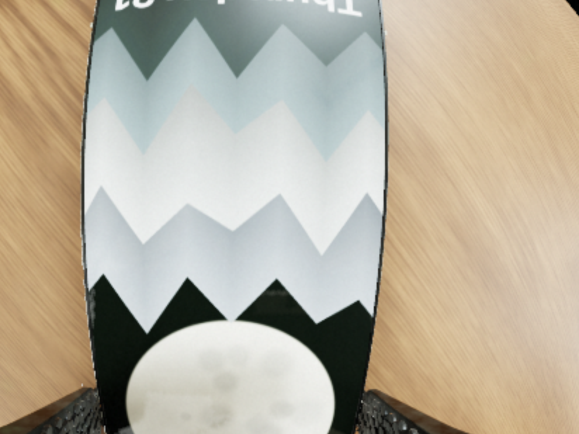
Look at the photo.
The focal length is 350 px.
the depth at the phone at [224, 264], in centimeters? 7.5
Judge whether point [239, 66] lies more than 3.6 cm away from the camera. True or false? true
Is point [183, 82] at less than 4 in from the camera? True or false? true
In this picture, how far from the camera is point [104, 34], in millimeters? 67
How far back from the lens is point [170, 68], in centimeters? 7.1
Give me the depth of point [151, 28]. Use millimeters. 69
